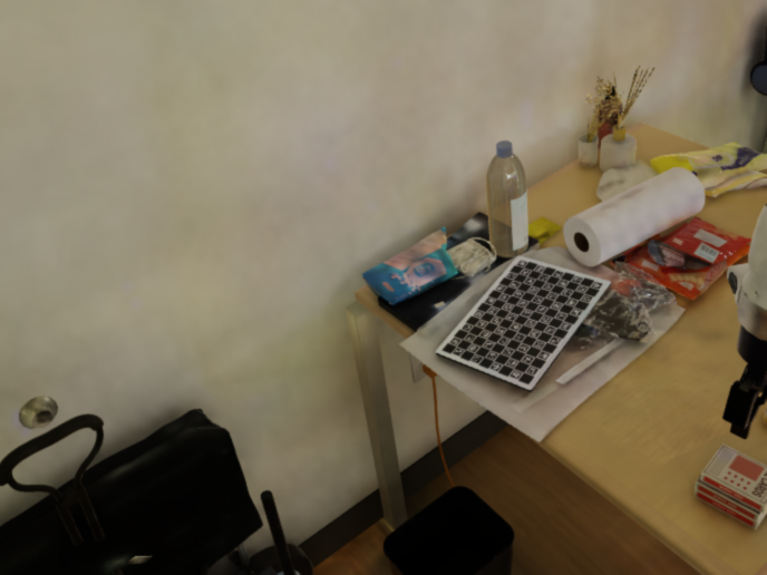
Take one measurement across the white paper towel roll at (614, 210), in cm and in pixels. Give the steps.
Physical size ≈ 29.3 cm
Opposite edges: (564, 237), (691, 172)
Size in the image = √((691 − 564)² + (237 − 172)²) = 143 px
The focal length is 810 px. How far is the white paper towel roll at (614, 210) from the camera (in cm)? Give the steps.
Depth = focal length × physical size / size in the image = 810 × 29.3 / 143 = 166.0 cm
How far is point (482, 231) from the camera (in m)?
1.746
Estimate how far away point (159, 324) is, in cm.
145.6
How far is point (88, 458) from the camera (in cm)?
128.1
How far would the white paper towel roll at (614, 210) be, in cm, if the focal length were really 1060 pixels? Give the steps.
Depth = focal length × physical size / size in the image = 1060 × 29.3 / 143 = 217.2 cm
